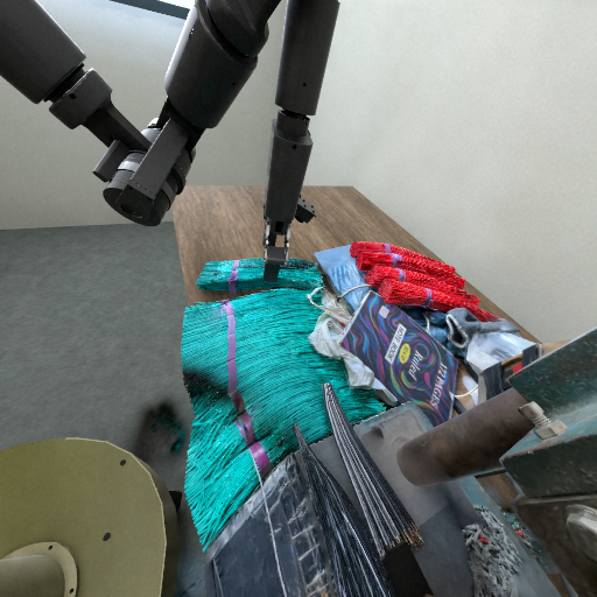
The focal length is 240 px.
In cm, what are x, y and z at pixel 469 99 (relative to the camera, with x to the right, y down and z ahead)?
(49.2, -57.3, 69.0)

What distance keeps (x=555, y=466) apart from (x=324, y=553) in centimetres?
23.2

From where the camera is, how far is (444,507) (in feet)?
0.902

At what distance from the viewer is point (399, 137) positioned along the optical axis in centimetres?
91.6

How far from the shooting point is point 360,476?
10.72 inches

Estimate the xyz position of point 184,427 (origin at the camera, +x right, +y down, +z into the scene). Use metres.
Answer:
(-0.450, 0.510, 0.948)

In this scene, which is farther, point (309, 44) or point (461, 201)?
point (461, 201)

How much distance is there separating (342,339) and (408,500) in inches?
8.19

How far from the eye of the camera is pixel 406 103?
866 millimetres

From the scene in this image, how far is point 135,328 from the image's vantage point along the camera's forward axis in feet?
3.950

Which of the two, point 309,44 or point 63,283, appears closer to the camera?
point 309,44

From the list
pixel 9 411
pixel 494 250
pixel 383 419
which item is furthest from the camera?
pixel 9 411

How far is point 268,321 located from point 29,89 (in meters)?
0.379

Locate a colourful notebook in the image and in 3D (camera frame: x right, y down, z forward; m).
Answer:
(419, 383), at (0.209, 0.146, 0.414)

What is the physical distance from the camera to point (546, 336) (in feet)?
2.069

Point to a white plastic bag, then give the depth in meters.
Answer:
[338,321], 0.466 meters

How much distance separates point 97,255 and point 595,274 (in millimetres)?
2156

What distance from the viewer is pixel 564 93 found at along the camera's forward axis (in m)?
0.528

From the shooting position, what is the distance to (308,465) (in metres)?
0.243
